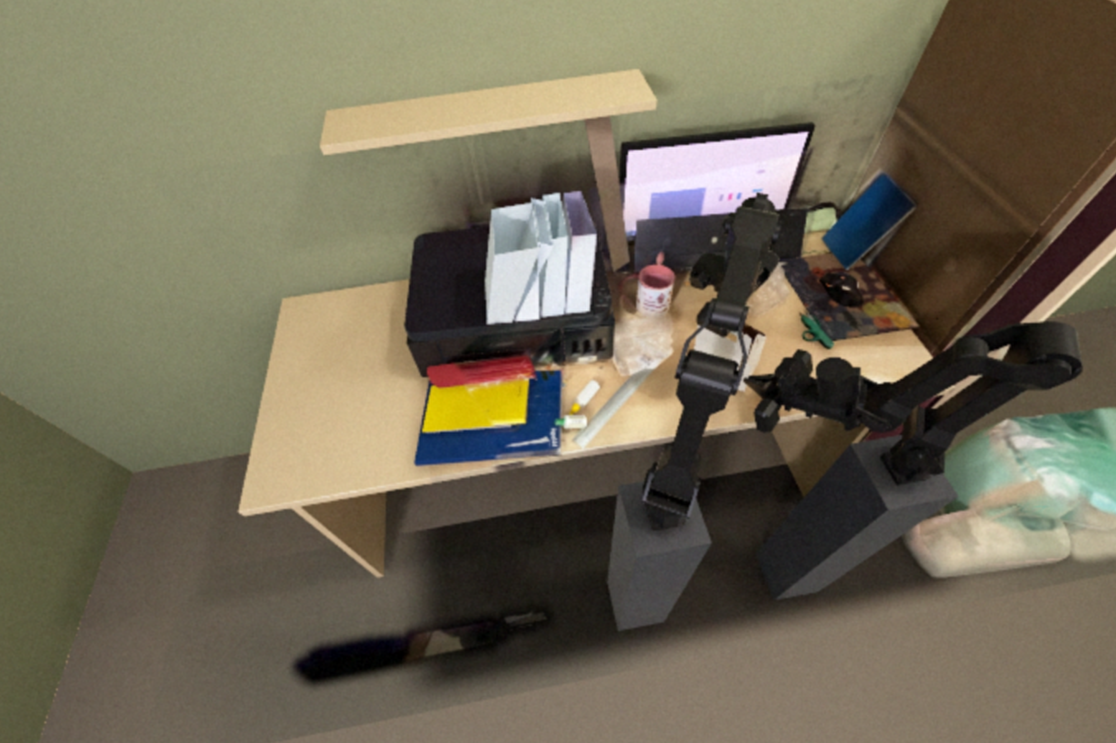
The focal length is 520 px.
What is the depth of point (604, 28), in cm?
99.7
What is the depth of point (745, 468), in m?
1.810
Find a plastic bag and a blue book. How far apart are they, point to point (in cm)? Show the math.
Plastic bag: pixel (1003, 528), depth ≈ 153.5 cm
Blue book: pixel (884, 195), depth ≈ 125.5 cm
Difference across the image ≈ 104.3 cm
Depth difference = 153.5 - 125.5 = 28.0 cm
Distance = √(difference across the image² + depth difference²) = √(104.3² + 28.0²) = 108.0 cm
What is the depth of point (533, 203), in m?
0.976
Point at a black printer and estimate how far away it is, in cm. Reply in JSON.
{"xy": [464, 331], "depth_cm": 107.6}
